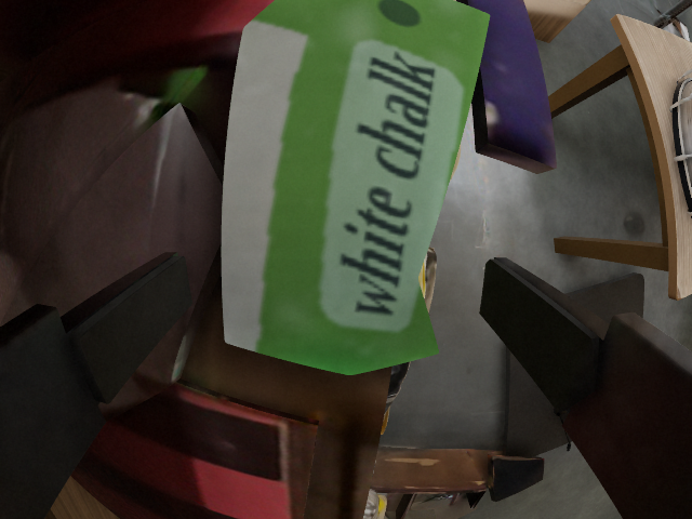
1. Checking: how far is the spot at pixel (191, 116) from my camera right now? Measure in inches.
3.9 in from the camera.
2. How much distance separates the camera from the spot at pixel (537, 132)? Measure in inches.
It's roughly 3.3 in from the lens.
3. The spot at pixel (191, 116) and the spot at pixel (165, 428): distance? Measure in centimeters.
~14.2 cm
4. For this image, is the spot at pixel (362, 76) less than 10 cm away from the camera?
yes
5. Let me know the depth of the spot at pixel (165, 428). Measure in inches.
Depth: 4.6 in.
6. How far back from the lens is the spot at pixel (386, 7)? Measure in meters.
0.074 m or so.
